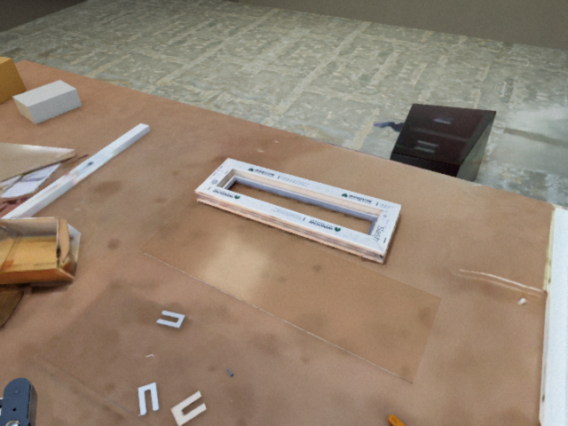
### How far back from the lens is the flat beige carton at (15, 170)? In centimeters, please. Return JSON.
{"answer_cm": 116.3}

### How far apart, point to point, are the flat beige carton at (15, 170) and the long white bar at (84, 169)? In centimeters, please. Return JSON.
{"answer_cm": 19.5}

### If you stretched a string from pixel (293, 168) straight to the white paper at (20, 189), how long would it be? In centimeters, please. Return JSON.
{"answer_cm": 77.0}

